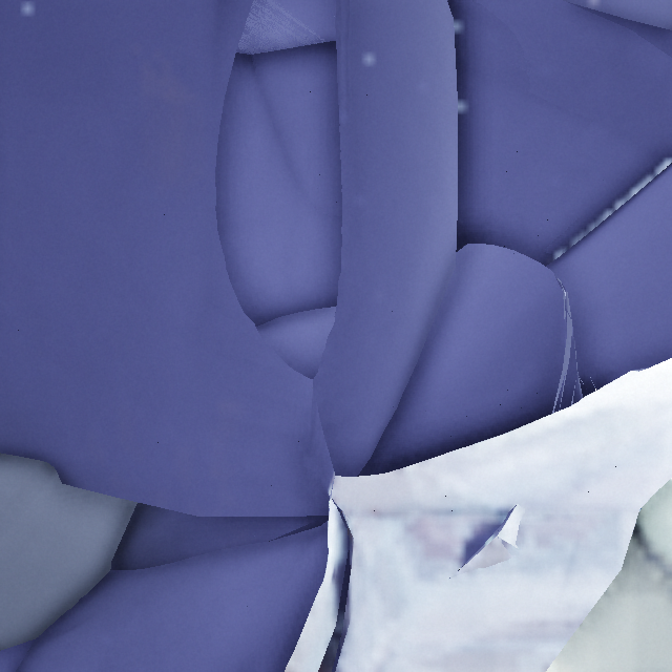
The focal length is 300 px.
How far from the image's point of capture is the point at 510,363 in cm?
2.5

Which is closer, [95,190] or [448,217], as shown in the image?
[95,190]

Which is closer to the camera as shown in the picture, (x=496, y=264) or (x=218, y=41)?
(x=218, y=41)

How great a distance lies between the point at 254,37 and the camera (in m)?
0.034

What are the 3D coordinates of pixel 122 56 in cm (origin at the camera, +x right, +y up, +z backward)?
(-1.0, 1.2, -1.3)

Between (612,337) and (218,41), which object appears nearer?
(218,41)

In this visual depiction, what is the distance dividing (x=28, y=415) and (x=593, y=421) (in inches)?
1.41

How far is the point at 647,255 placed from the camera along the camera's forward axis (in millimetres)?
35

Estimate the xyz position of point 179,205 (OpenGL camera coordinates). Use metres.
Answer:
(-0.008, 0.007, -0.016)

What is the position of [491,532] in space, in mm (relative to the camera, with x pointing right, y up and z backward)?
(9, -11, -17)

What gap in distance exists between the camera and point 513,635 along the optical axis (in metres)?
0.016

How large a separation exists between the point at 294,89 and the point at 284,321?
32 millimetres

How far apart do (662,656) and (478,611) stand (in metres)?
0.013

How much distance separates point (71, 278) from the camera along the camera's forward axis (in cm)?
1.7

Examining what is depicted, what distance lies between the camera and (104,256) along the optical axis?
0.056 ft

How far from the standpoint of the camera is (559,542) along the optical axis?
0.057ft

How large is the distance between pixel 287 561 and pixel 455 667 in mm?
11

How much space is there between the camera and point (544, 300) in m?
0.026

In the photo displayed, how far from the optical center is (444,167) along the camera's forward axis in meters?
0.034
